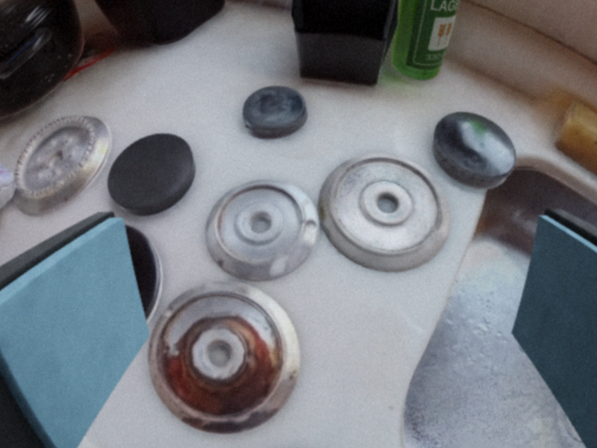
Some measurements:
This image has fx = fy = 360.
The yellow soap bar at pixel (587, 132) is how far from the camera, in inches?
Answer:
10.7 in
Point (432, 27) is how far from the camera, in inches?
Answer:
11.6 in
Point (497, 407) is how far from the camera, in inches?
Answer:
12.6 in
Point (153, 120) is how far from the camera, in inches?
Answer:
13.7 in
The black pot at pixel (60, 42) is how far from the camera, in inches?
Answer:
14.2 in
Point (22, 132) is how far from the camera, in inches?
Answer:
14.4 in
